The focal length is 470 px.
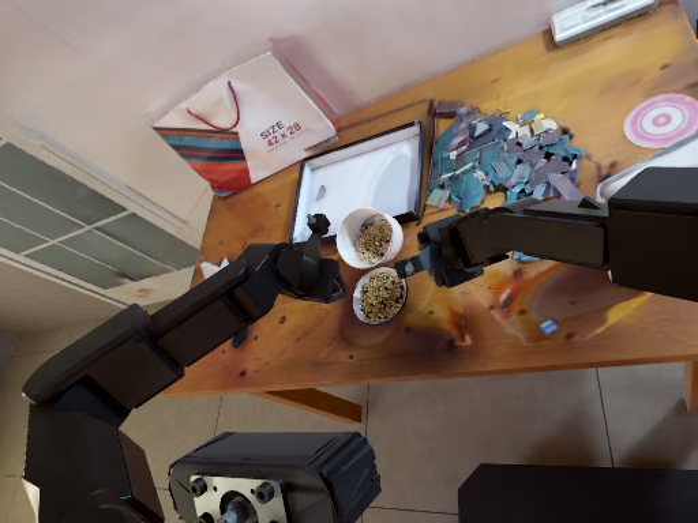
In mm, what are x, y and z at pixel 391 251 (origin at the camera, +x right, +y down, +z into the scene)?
(81, -19, 885)

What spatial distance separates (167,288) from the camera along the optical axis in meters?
2.438

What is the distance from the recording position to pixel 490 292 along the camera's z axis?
79.6cm

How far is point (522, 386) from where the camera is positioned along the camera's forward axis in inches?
55.93

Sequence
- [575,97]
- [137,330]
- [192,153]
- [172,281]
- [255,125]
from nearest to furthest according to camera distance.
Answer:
[137,330]
[575,97]
[255,125]
[192,153]
[172,281]

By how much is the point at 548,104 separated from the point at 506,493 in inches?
34.36

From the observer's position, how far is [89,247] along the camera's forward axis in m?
2.089

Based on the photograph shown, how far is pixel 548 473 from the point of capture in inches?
42.21

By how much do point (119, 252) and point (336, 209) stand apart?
56.99 inches

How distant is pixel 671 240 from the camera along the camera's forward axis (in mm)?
402

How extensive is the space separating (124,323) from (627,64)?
0.930 meters

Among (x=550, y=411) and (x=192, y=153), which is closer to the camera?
(x=192, y=153)

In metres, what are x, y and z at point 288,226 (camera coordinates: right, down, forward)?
(-0.150, -0.086, 1.152)

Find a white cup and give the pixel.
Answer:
(345, 234)

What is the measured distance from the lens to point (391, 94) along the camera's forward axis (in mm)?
1153

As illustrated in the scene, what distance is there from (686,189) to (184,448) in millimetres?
2140

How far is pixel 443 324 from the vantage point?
2.680 feet

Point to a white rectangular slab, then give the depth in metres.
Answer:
(595, 21), 0.885 metres

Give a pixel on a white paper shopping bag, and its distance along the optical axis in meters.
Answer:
[259,128], 1.183 meters

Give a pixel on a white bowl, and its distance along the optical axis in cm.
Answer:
(357,296), 90.1 cm

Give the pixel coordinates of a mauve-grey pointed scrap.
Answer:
(556, 180)

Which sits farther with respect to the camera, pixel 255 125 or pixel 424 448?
pixel 424 448
